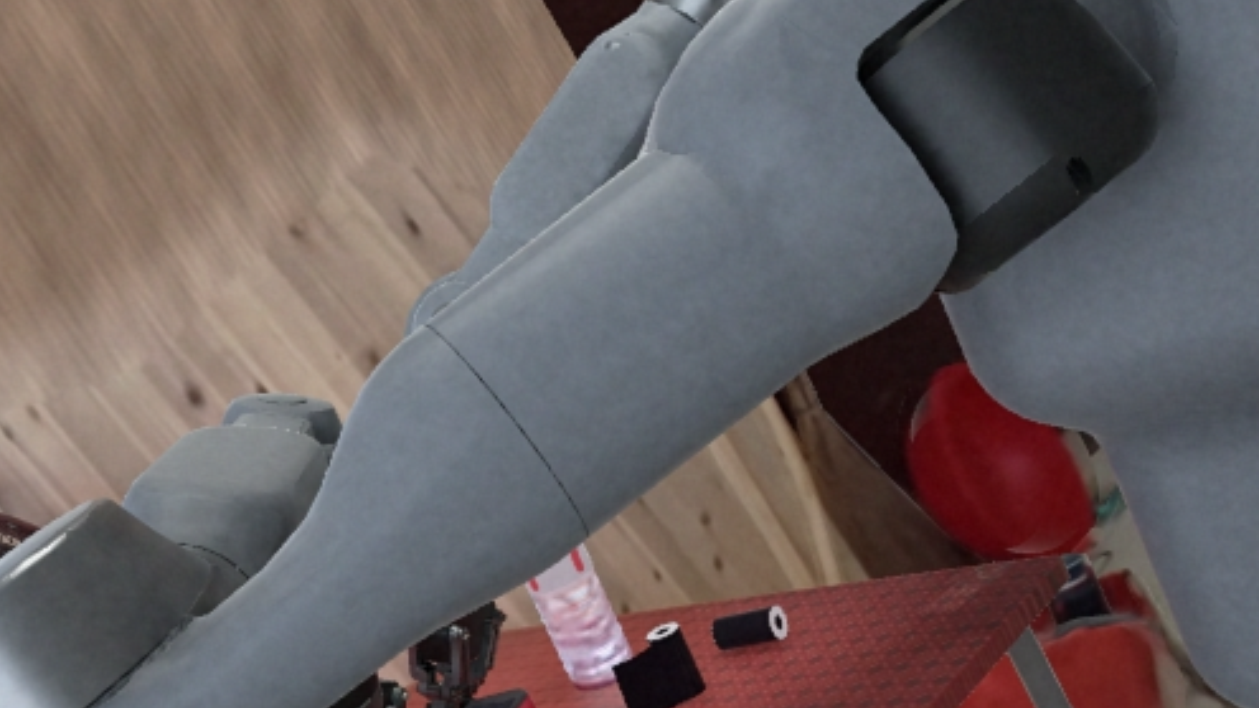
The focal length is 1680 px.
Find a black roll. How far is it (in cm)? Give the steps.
Position in the image: (661, 688)
Opposite edges: (619, 689), (692, 656)
Size in pixels = √((692 − 619)² + (689 − 656)²) = 80 px
Real size ≈ 6.8 cm
Depth = focal length × real size / size in pixels = 1680 × 6.8 / 80 = 142.8 cm
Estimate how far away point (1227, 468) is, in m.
0.667
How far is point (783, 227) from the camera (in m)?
0.510
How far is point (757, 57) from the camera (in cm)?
51.6
